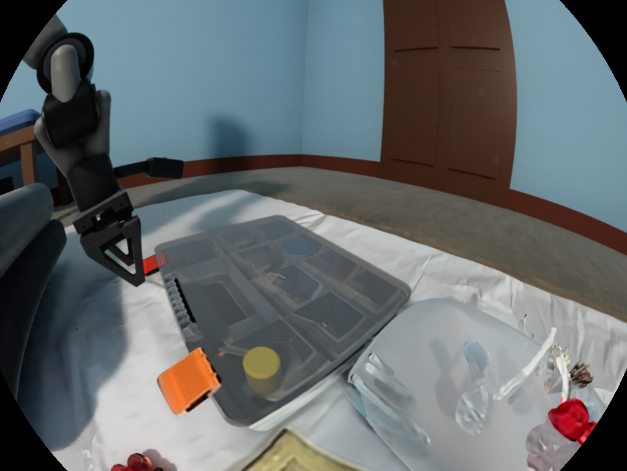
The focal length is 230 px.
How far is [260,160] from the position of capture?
6.173 feet

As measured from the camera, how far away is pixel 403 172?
1.474 m

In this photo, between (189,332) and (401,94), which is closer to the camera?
(189,332)

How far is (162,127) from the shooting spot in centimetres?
124.6

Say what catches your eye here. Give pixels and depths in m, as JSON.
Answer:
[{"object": "grey compartment box", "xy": [280, 286], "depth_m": 0.247}]

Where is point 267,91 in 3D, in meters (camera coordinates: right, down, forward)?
(-0.391, -1.214, 1.703)

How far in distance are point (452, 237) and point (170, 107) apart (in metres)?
1.747

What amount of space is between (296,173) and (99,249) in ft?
5.162

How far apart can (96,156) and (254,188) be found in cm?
92.0

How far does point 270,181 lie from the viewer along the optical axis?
1273 millimetres

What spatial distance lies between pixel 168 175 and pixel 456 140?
4.779 ft

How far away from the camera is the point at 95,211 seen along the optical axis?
0.483ft

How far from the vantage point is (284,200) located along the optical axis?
2.752ft

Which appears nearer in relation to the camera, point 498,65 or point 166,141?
point 498,65

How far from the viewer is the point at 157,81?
1.087 meters

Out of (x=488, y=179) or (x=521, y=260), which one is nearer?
(x=521, y=260)

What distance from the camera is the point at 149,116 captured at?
3.770ft

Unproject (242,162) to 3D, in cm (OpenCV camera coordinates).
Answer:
(-57.0, -59.0, 177.1)
